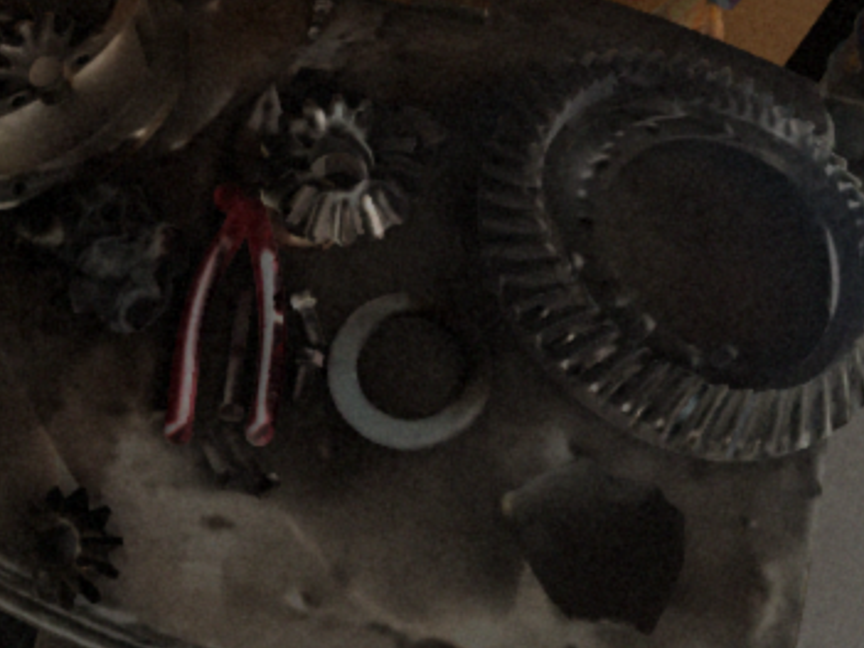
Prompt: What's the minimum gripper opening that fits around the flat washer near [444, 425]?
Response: Looks like 84 mm.

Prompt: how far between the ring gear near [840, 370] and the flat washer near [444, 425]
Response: ~227 mm

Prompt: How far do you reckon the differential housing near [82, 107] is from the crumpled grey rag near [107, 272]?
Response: approx 102 mm

